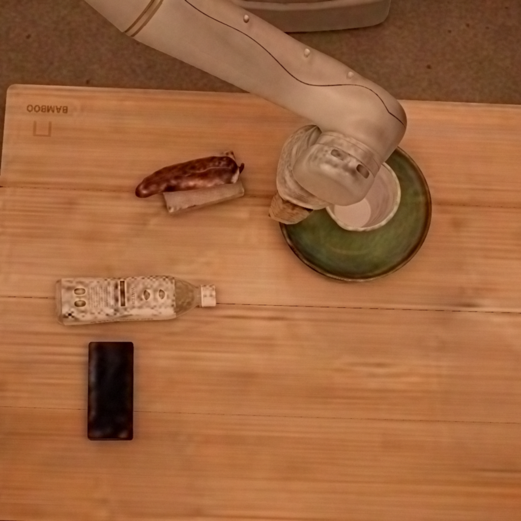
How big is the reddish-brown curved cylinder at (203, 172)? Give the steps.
Actual size: about 14.2 cm
Edge pixels: (139, 182), (244, 166)
Size in pixels = sqrt((244 - 139)^2 + (182 - 166)^2) = 106 px
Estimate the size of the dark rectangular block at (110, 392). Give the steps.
Actual size: about 13.0 cm
Edge pixels: (110, 342), (110, 440)
Size in pixels = 440 - 342 = 98 px
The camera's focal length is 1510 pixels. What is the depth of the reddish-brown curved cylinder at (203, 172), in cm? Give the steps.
Depth = focal length * actual size / size in pixels = 1510 * 14.2 / 106 = 202.3 cm
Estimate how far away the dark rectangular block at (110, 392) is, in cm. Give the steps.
Depth = focal length * actual size / size in pixels = 1510 * 13.0 / 98 = 200.3 cm
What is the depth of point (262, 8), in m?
2.443
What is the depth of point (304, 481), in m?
2.017
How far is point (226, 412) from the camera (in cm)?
202.9
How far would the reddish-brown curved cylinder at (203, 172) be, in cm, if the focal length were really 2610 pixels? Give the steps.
Depth = focal length * actual size / size in pixels = 2610 * 14.2 / 106 = 349.6 cm
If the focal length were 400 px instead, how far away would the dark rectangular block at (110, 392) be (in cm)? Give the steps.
Depth = focal length * actual size / size in pixels = 400 * 13.0 / 98 = 53.1 cm
